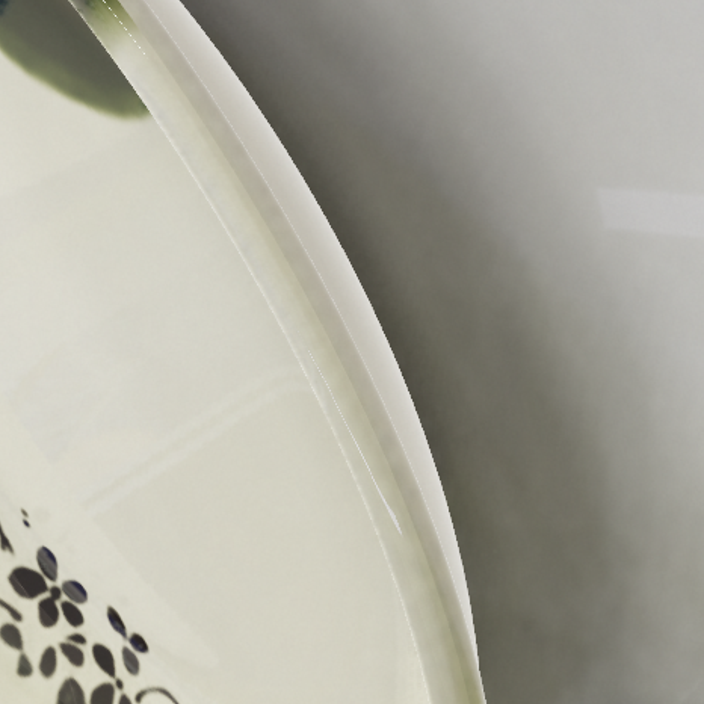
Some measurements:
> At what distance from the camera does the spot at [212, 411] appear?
138 millimetres
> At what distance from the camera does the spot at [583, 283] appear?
99 millimetres
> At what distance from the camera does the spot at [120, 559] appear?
178 millimetres
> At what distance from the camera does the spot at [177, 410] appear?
144 millimetres
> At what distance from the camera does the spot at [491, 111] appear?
97 millimetres
